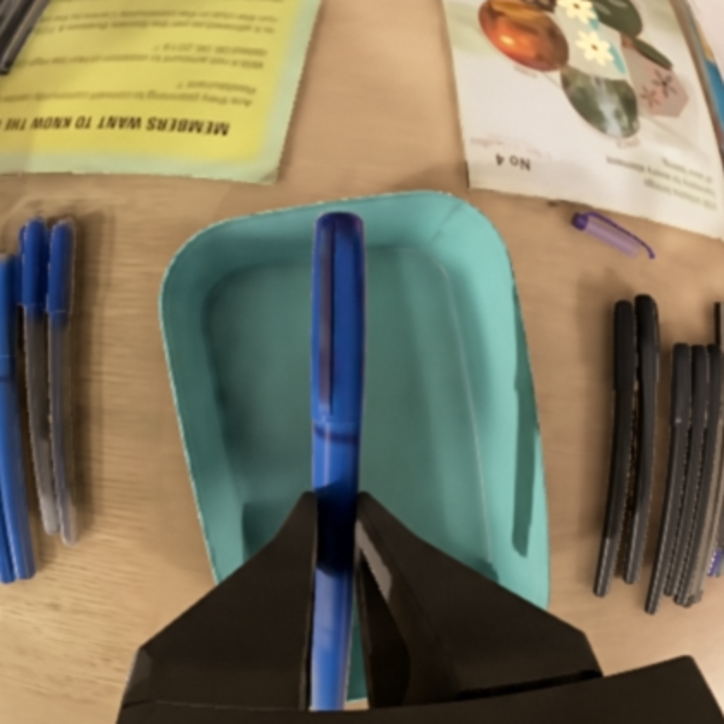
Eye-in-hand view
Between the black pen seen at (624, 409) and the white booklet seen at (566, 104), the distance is 6 inches.
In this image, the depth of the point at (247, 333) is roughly 8 inches.
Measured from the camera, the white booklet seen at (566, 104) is 9 inches away.
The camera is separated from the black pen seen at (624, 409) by 8 inches.
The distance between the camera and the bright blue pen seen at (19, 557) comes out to 7 inches.
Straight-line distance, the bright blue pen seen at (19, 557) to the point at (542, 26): 15 inches.
